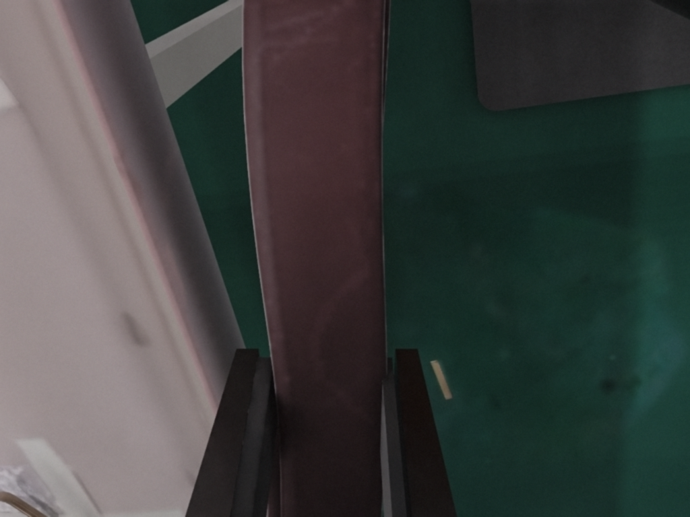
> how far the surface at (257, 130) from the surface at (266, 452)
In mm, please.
52 mm
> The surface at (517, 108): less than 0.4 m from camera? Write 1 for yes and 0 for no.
0
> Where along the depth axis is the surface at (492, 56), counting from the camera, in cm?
88.9 cm
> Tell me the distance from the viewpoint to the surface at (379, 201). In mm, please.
91 mm
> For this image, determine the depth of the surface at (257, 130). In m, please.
0.086 m
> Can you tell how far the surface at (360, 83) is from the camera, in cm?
8.5 cm
